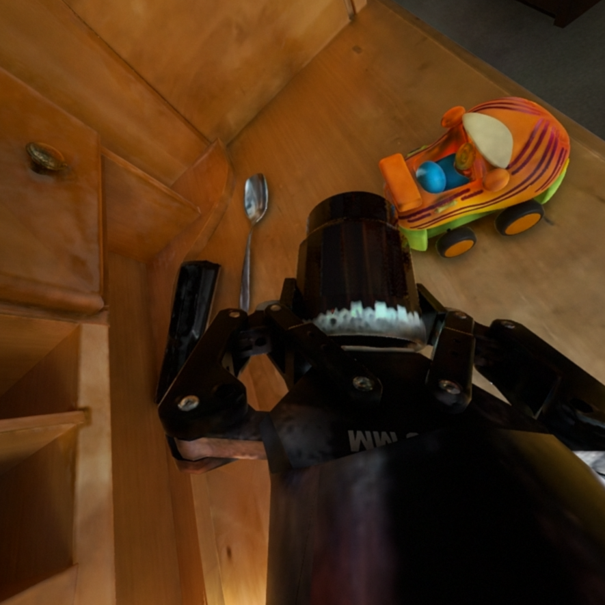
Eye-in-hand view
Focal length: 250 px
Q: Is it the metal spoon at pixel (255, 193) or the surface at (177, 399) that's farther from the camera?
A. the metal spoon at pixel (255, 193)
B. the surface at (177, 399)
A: A.
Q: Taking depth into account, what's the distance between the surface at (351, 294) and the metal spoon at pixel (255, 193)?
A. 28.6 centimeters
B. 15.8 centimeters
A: A.
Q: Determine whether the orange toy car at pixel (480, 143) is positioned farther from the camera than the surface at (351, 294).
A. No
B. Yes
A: B.
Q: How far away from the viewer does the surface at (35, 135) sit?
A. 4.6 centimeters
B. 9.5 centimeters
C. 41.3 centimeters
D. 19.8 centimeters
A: D.
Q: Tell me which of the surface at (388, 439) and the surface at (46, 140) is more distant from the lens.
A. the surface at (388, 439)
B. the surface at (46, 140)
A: B.
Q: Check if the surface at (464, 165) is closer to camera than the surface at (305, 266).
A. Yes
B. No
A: B.
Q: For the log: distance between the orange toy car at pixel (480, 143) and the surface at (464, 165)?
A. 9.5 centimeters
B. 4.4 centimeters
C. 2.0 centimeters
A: C.
